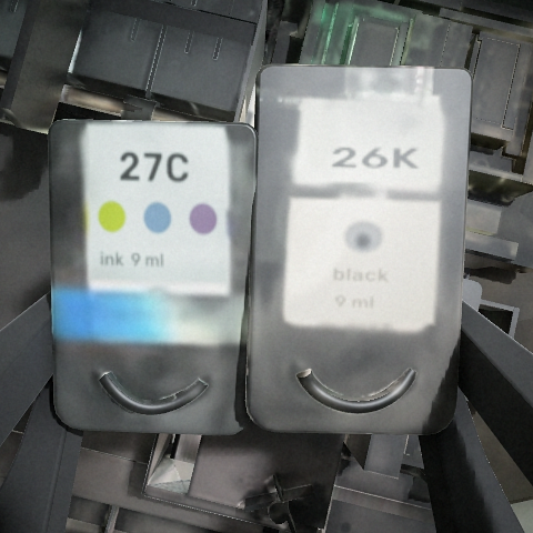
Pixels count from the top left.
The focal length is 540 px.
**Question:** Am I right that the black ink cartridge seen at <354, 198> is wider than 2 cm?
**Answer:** yes

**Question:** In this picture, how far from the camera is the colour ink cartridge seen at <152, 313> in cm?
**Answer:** 8.6

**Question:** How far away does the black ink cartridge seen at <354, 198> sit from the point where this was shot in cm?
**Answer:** 8.2

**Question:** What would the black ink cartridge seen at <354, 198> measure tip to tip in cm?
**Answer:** 5.6

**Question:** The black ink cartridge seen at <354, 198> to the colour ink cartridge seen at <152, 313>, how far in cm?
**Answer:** 3.6

